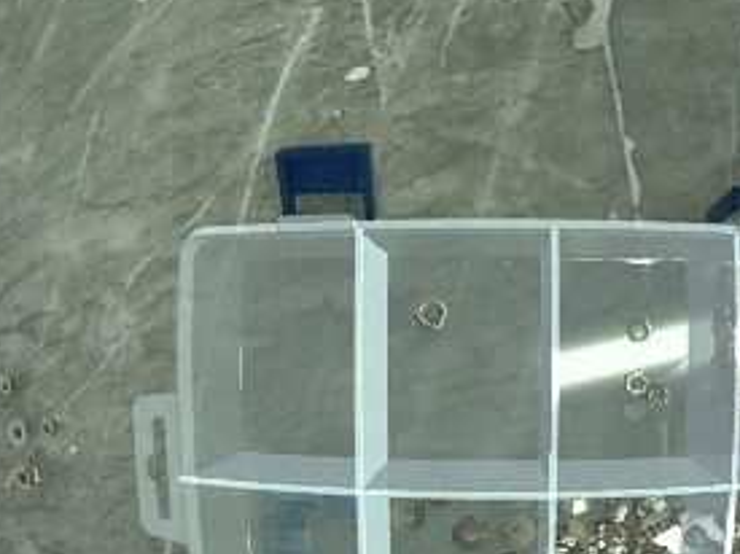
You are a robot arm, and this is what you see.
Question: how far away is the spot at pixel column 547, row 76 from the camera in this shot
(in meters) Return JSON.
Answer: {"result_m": 0.183}

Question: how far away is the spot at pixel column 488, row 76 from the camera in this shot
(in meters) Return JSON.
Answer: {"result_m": 0.187}

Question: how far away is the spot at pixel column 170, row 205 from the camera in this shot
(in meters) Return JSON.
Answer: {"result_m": 0.205}

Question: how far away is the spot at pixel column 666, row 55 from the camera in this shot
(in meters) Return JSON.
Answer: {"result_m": 0.176}

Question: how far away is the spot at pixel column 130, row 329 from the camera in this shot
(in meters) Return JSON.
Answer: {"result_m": 0.204}

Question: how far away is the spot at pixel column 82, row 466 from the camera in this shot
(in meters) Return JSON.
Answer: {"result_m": 0.204}

